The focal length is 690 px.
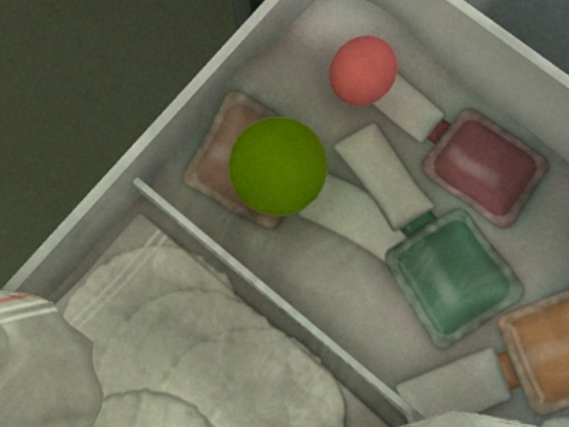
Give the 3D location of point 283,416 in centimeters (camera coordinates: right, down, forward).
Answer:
(0.0, 5.2, 17.7)

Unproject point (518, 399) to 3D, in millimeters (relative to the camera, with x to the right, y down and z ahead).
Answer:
(65, 51, 192)

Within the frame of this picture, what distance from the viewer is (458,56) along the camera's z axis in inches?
8.30

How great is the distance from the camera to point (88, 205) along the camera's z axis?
0.18m

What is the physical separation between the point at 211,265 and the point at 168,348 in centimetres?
2.6

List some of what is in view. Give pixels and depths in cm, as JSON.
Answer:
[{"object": "green ball", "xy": [265, 171], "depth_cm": 16.7}, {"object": "pink sphere", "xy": [370, 70], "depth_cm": 18.1}]

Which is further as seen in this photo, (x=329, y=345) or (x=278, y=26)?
(x=278, y=26)

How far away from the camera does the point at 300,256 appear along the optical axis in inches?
7.36

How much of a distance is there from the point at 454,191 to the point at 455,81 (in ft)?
0.13

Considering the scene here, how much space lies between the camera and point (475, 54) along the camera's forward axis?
205 millimetres

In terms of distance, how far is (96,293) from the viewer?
0.19 m

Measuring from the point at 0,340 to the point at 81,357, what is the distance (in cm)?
1.8

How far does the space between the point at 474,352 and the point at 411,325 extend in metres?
0.02

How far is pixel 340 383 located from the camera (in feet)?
0.59

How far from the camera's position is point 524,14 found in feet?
0.79

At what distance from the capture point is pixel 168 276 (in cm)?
19.0
